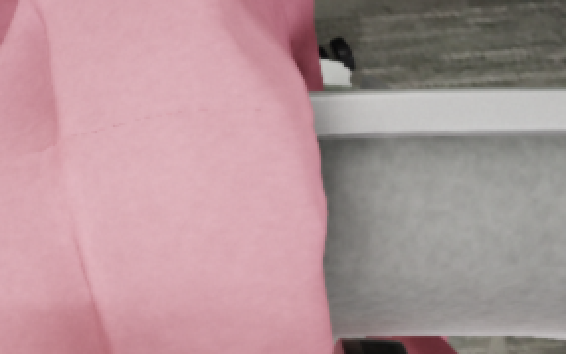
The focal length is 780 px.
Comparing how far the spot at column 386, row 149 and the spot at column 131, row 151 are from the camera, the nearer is the spot at column 131, row 151.
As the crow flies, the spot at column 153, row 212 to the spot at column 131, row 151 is 0.9 cm.
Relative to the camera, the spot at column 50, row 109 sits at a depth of 10.6 cm.
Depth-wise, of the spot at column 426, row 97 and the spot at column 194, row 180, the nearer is the spot at column 194, row 180.
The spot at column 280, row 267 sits 10.6 cm from the camera.
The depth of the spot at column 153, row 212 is 10.0 cm.
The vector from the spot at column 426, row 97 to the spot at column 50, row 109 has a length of 5.9 cm.
